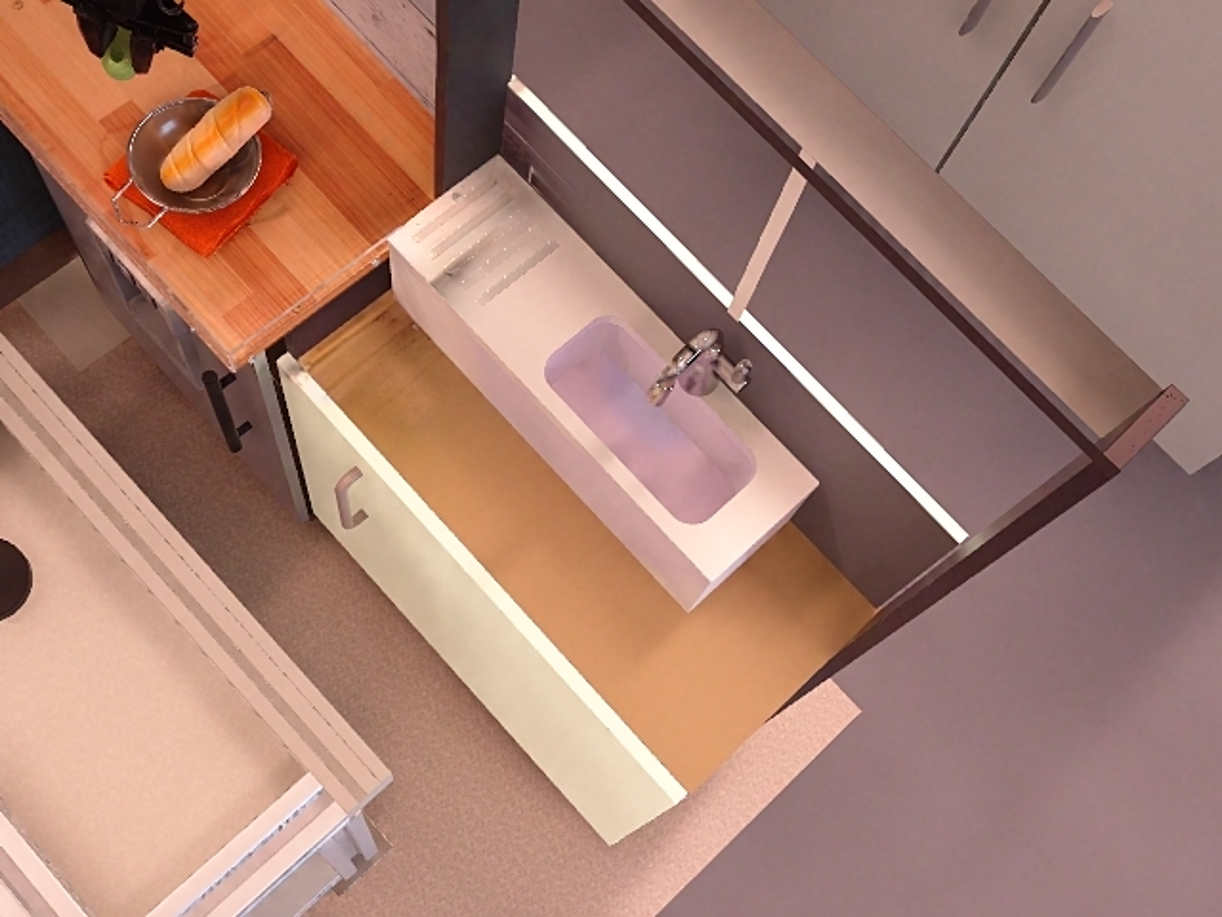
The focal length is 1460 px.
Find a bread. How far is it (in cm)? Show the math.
Location: (212, 153)
Opposite edges: (167, 187), (260, 93)
Size in pixels = sqrt((260 - 167)^2 + (187 - 93)^2) = 132 px
Actual size: about 9.6 cm
Distance = focal length * actual size / size in pixels = 1460 * 9.6 / 132 = 106.2 cm
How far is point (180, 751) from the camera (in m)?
1.003
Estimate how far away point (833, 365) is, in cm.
167.3
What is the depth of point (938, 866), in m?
1.502
